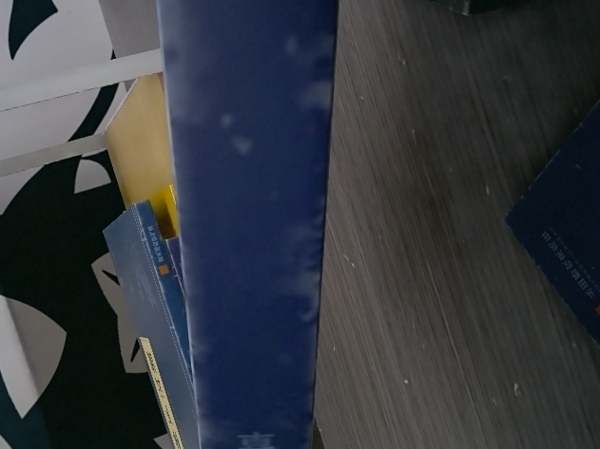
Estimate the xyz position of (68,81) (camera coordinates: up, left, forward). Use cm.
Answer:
(7.3, 11.7, 34.3)

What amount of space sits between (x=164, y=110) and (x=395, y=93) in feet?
0.546

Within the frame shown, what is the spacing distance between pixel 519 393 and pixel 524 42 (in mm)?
116

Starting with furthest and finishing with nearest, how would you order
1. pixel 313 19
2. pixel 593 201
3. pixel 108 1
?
1. pixel 108 1
2. pixel 593 201
3. pixel 313 19

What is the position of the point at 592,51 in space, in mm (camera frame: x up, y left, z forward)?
(42, -71, 173)

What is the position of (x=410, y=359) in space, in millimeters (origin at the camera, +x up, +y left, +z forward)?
(-57, -46, 291)

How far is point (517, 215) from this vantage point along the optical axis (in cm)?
19.9

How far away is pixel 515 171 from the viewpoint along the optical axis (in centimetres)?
20.7

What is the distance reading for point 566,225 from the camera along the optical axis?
18.4 centimetres

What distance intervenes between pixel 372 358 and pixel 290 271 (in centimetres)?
28.7

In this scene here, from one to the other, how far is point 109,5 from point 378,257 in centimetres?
38.8

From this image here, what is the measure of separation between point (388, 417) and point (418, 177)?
5.14 inches

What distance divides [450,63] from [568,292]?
7.9 cm

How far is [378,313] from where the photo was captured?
0.304 m

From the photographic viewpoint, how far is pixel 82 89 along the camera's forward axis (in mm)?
346

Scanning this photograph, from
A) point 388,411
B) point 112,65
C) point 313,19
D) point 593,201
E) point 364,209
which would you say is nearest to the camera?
point 313,19

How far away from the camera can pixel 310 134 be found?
0.038m

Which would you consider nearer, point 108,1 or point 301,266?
point 301,266

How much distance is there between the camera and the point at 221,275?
0.141 ft

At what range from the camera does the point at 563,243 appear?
0.613ft

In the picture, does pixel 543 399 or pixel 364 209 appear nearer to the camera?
pixel 543 399

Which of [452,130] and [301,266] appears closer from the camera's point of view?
[301,266]

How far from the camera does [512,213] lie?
0.201m
